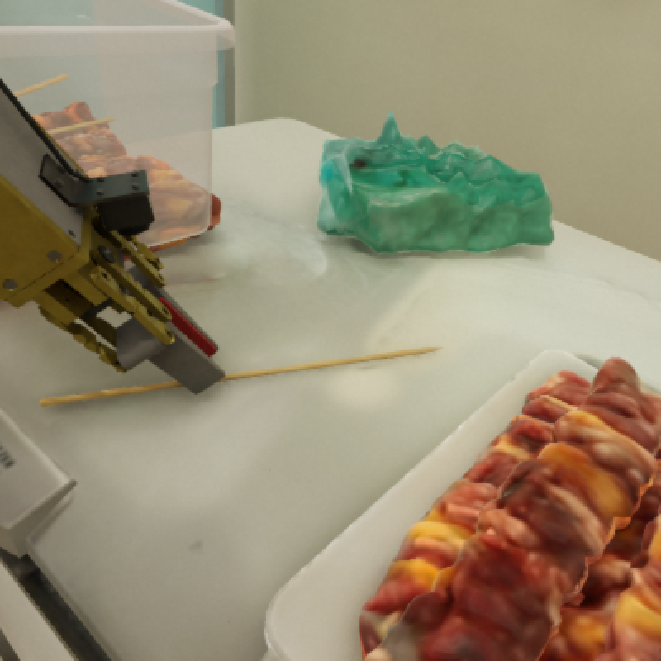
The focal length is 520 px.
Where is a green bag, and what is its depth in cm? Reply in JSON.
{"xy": [498, 212], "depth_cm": 53.8}
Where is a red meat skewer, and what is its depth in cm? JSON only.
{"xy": [610, 443], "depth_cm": 26.8}
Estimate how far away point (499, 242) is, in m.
0.548
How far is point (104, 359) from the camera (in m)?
0.266
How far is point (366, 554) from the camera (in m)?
0.243
